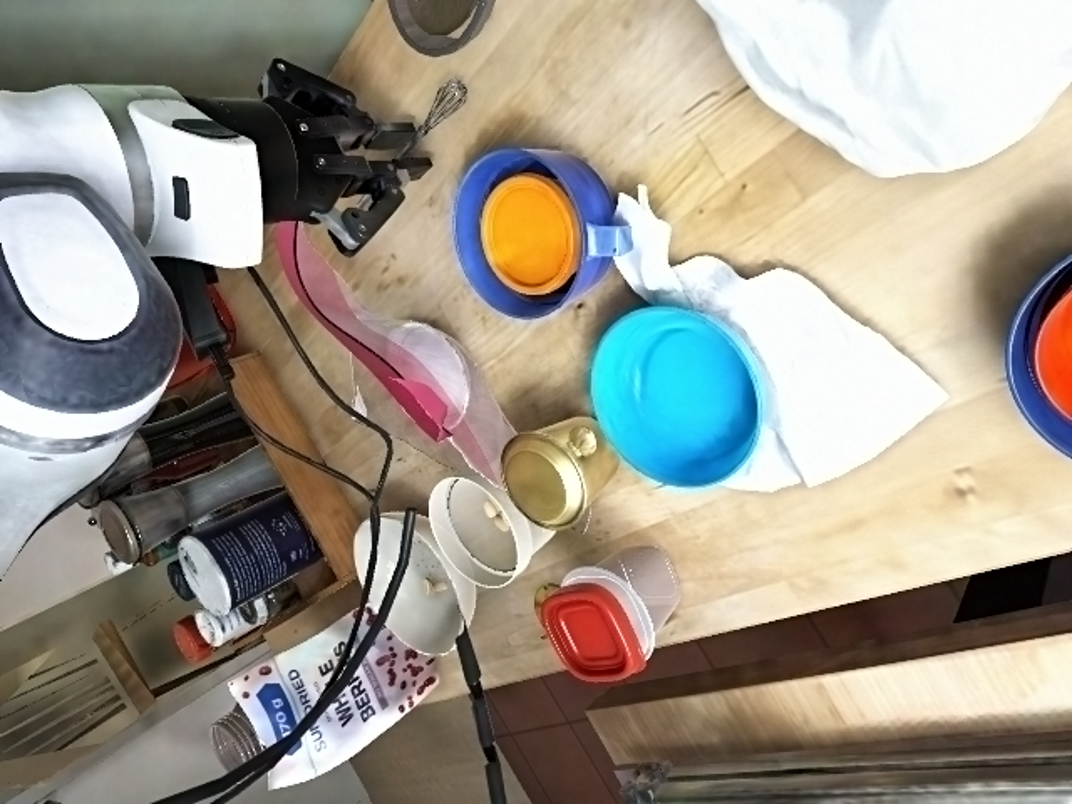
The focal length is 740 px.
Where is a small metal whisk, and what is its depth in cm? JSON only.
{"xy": [412, 144], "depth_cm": 56.1}
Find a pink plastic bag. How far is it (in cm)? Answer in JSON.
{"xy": [461, 396], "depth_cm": 56.8}
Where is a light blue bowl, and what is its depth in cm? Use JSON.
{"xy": [695, 417], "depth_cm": 48.3}
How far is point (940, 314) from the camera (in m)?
0.380
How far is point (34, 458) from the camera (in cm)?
34.5
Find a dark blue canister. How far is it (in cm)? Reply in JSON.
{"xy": [277, 531], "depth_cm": 73.7}
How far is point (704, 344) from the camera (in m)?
0.462
